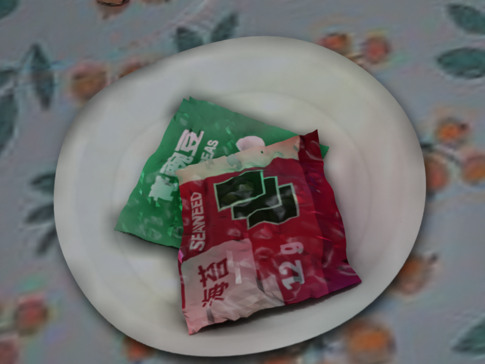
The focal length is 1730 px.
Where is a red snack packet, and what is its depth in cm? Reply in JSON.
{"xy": [230, 213], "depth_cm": 95.9}
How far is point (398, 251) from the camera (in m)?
0.935
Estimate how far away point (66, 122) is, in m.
1.037
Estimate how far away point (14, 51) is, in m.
1.071
